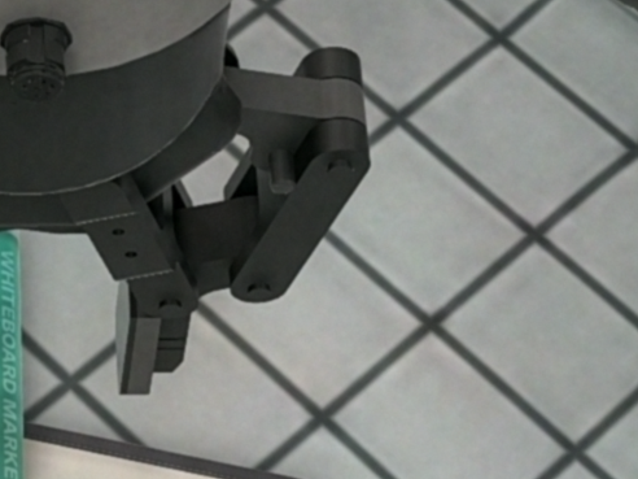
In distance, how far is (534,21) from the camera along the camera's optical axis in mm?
761

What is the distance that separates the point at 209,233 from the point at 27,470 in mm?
100

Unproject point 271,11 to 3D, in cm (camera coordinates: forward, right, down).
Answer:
(75.5, -1.2, -5.9)

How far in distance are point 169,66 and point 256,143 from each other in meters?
0.069

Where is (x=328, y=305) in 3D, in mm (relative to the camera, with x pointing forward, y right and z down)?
(711, 2, 16)

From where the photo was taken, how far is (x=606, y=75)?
0.754 metres

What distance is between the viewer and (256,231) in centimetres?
58.7

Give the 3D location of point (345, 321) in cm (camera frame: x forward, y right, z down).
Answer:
(70.9, 0.6, 2.0)

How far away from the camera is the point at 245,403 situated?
0.695 metres

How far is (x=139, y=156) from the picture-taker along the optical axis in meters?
0.518

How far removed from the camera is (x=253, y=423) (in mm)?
692

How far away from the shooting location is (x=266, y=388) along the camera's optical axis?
697 millimetres

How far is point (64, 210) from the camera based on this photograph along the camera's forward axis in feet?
1.871

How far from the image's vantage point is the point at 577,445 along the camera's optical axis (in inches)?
27.48

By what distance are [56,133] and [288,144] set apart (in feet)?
0.259
